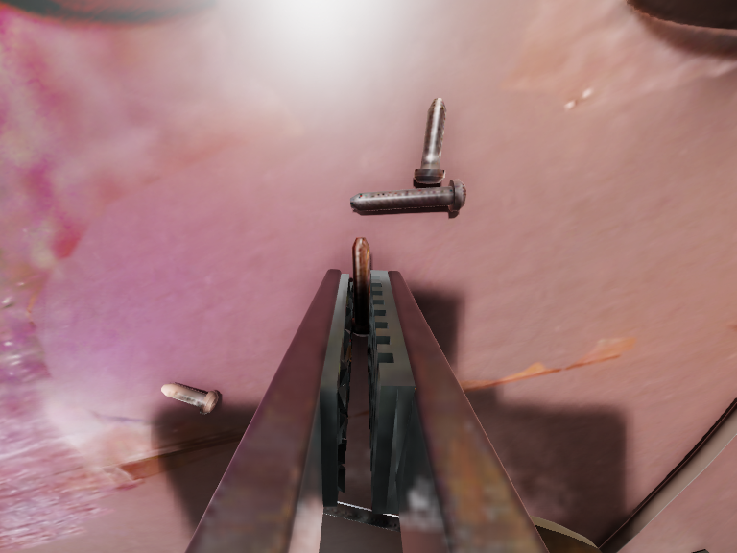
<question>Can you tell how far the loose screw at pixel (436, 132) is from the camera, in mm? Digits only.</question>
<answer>56</answer>
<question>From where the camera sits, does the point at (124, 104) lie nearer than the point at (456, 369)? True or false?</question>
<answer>True</answer>
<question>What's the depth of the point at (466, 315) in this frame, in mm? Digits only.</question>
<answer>78</answer>
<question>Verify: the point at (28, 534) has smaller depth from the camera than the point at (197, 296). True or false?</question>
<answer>False</answer>
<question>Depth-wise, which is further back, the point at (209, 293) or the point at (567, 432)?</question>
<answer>point at (567, 432)</answer>
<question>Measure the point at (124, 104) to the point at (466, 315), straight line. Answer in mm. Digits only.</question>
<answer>92</answer>
